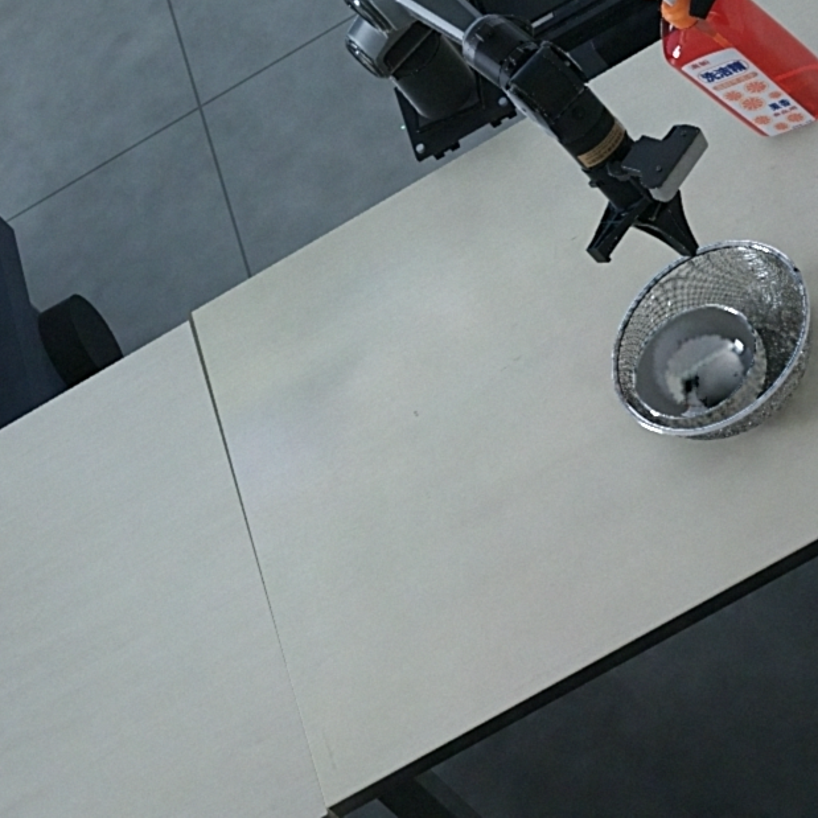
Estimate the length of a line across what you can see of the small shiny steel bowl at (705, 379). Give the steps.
Physical size ≈ 13.6 cm
Edge pixels: (638, 398), (759, 337)
Size in pixels = √((759 − 638)² + (398 − 337)²) = 136 px
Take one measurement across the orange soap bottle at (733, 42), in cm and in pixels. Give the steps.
Physical size ≈ 10.2 cm
Edge pixels: (697, 87), (762, 9)
Size in pixels = √((762 − 697)² + (87 − 9)²) = 102 px
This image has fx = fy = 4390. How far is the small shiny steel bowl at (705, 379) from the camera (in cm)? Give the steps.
Depth = focal length × physical size ÷ size in pixels = 4390 × 13.6 ÷ 136 = 439.0 cm
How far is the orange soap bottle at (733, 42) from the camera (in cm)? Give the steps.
Depth = focal length × physical size ÷ size in pixels = 4390 × 10.2 ÷ 102 = 439.0 cm
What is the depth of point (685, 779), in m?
5.120
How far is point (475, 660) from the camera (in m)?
4.357
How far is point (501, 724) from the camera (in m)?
4.321
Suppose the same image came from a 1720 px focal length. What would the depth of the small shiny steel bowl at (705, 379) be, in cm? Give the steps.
Depth = focal length × physical size ÷ size in pixels = 1720 × 13.6 ÷ 136 = 172.0 cm
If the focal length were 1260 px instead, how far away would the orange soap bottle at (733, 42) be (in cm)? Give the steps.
Depth = focal length × physical size ÷ size in pixels = 1260 × 10.2 ÷ 102 = 126.0 cm
